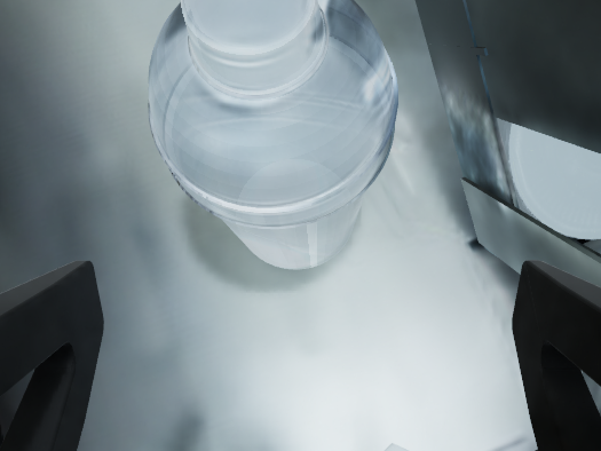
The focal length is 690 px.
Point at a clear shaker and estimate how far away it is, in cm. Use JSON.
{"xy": [298, 151], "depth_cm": 22.2}
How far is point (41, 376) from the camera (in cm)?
10.5
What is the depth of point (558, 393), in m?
0.103
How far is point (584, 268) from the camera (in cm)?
25.2
